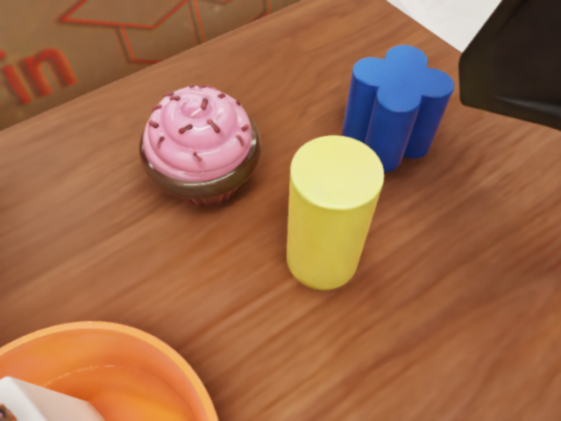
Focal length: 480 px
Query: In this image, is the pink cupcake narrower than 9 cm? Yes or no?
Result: yes
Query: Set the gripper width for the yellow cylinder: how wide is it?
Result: I'd put it at 2.8 cm.
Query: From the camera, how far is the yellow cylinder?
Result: Close to 14.8 cm.
